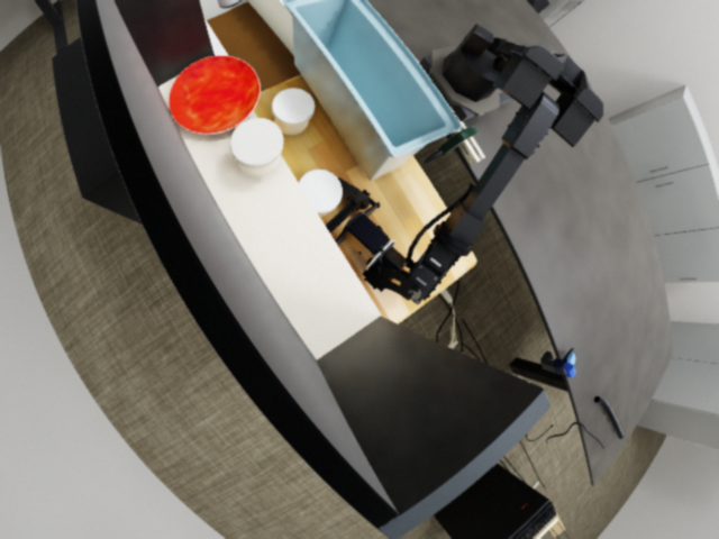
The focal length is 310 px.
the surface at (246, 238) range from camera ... 261 millimetres.
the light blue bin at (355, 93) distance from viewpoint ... 296 millimetres.
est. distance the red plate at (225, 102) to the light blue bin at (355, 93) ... 137 millimetres.
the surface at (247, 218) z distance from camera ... 262 millimetres.
